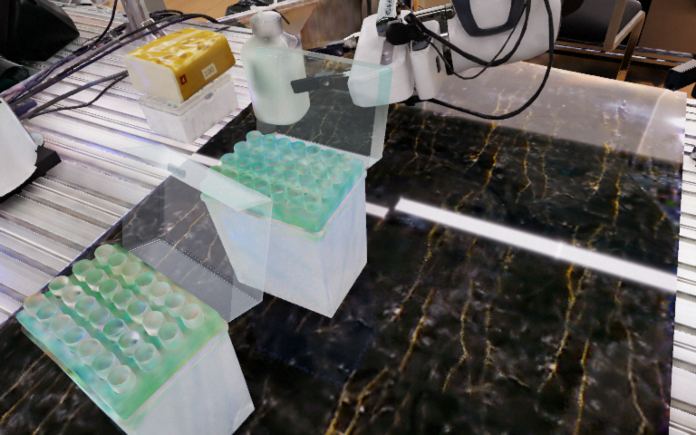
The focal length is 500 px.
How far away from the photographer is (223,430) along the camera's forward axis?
398 mm

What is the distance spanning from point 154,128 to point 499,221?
0.51 m

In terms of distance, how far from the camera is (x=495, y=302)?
1.609ft

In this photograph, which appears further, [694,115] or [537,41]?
[694,115]

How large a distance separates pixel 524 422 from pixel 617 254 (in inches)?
8.71

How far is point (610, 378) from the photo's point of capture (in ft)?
1.40

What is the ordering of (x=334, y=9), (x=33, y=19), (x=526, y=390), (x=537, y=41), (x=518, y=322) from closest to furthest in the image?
(x=526, y=390) < (x=518, y=322) < (x=537, y=41) < (x=334, y=9) < (x=33, y=19)

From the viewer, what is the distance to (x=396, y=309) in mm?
493

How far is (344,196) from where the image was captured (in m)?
0.43

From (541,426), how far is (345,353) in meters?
0.17

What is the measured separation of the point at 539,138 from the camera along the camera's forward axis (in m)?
0.68

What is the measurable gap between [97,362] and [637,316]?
1.481 feet

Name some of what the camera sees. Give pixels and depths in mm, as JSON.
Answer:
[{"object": "white tip box", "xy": [217, 91], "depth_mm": 742}, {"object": "mottled yellow-brown package", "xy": [211, 54], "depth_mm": 706}]

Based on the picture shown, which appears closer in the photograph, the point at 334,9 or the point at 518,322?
the point at 518,322

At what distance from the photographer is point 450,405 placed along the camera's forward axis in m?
0.42

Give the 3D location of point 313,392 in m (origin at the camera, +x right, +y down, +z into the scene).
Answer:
(-0.030, 0.152, 0.437)

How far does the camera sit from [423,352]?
1.498 feet

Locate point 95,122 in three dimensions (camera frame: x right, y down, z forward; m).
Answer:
(-0.398, -0.149, 0.793)
